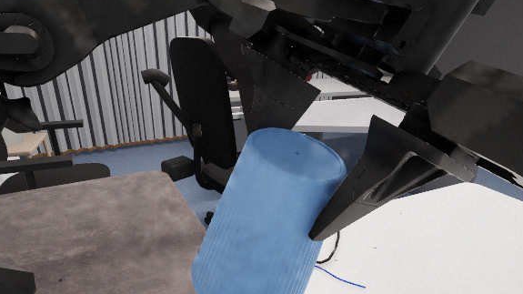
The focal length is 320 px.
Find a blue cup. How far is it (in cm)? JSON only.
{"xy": [302, 175], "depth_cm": 15.8}
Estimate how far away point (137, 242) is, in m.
0.583
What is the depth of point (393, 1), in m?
0.094
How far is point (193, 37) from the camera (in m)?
1.226
